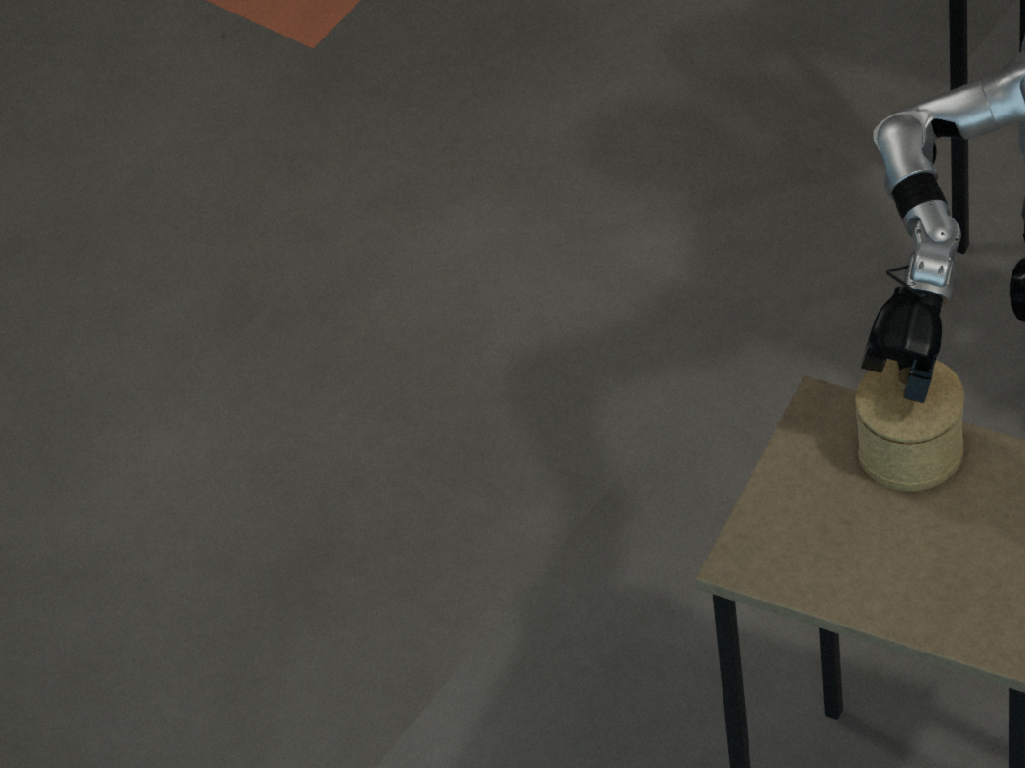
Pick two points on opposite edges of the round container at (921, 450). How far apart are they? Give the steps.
Real size ≈ 13.0 cm
Opposite edges: (858, 450), (963, 451)
Size in the image = √((963 - 858)² + (451 - 450)²) = 105 px
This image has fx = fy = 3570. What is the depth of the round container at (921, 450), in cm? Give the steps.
Depth = focal length × real size / size in the image = 3570 × 13.0 / 105 = 442.0 cm
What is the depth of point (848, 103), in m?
5.870
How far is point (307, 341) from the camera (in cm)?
563.8
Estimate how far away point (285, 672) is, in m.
5.235
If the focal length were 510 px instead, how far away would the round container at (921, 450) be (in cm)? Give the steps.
Depth = focal length × real size / size in the image = 510 × 13.0 / 105 = 63.1 cm
